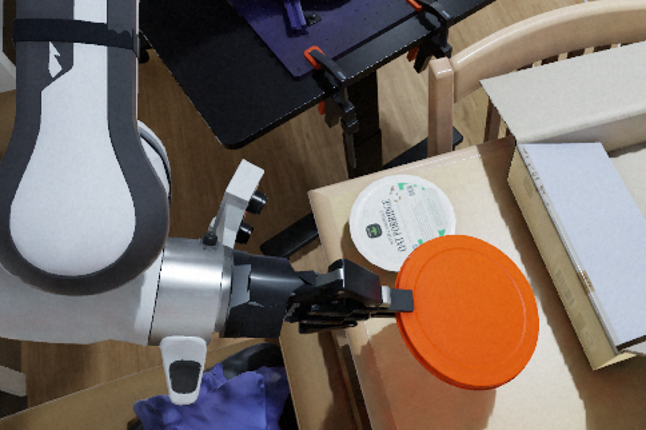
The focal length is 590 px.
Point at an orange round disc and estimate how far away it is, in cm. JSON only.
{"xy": [487, 290], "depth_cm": 60.9}
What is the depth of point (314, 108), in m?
1.841
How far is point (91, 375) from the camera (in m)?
1.422
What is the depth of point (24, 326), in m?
0.418
